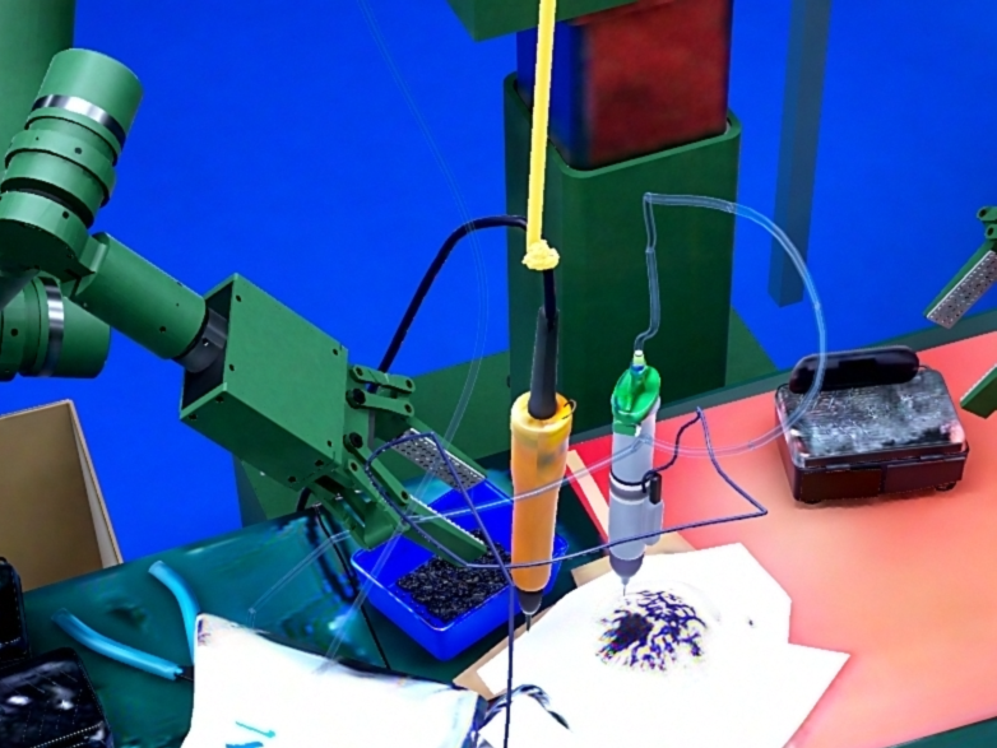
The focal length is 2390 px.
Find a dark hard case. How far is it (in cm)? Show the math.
Position in the image: (840, 449)
Edges: (862, 349), (877, 496)
Size in the image = sqrt((877 - 862)**2 + (496 - 349)**2) = 148 px
True size ~ 10.4 cm
Distance from the camera = focal length * true size / size in the image = 2390 * 10.4 / 148 = 167.9 cm
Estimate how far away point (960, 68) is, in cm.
326.3
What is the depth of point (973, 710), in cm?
154.7
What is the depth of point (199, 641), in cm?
153.1
